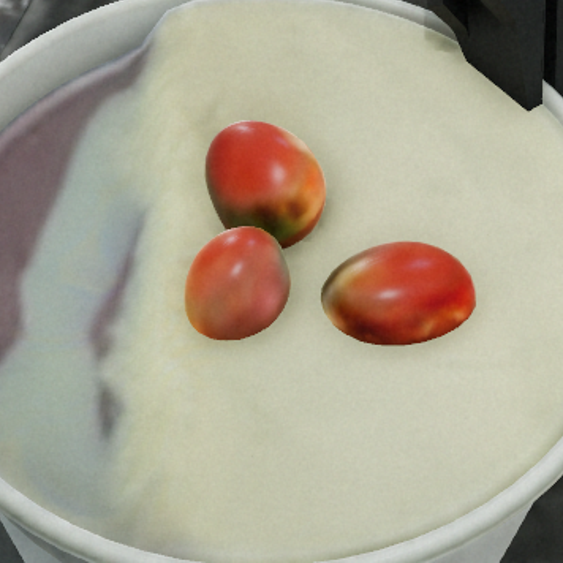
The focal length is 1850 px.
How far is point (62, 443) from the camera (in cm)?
32.2
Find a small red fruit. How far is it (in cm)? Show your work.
Location: (280, 173)
Opposite edges: (205, 162), (325, 203)
Size in pixels = sqrt((325 - 205)**2 + (203 - 162)**2) = 127 px
Physical size ~ 2.4 cm
Distance from the camera = focal length * physical size / size in pixels = 1850 * 2.4 / 127 = 35.0 cm
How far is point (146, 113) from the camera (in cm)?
36.5
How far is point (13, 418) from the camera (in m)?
0.326
